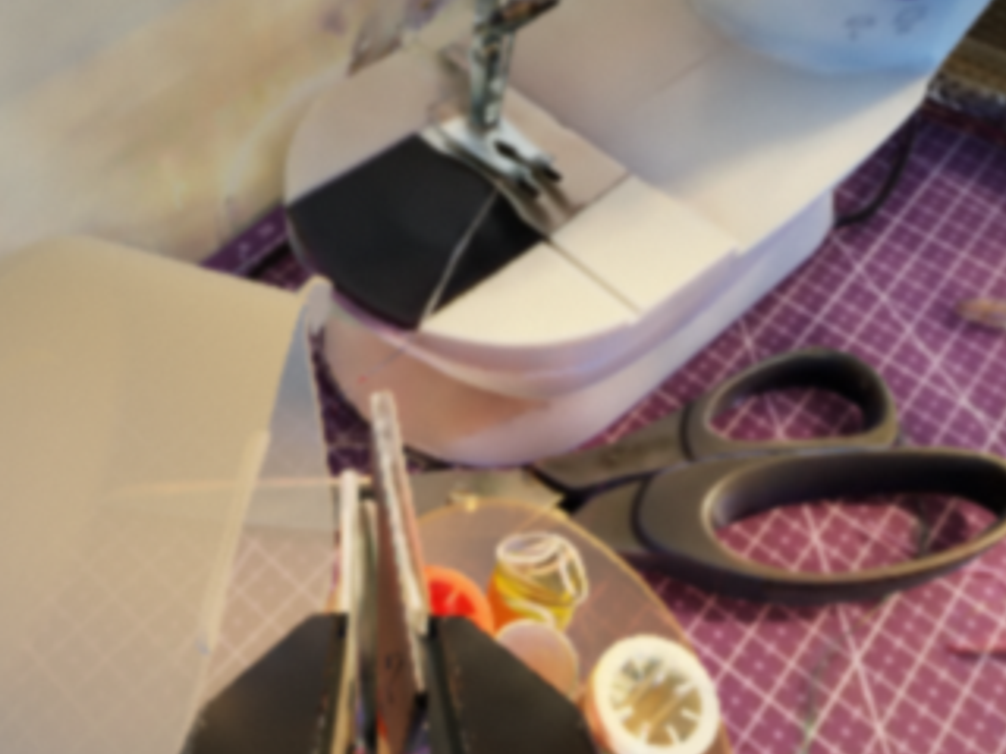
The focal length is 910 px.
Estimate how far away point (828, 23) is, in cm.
21.9
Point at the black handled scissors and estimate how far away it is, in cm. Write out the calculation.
Position in the image: (646, 491)
Edges: (691, 402), (756, 602)
Size in the image = √((756 − 691)² + (602 − 402)²) = 210 px
Real size ≈ 4.7 cm
Depth = focal length × real size ÷ size in the image = 910 × 4.7 ÷ 210 = 20.4 cm
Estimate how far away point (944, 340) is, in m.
0.25
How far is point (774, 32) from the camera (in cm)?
22.4
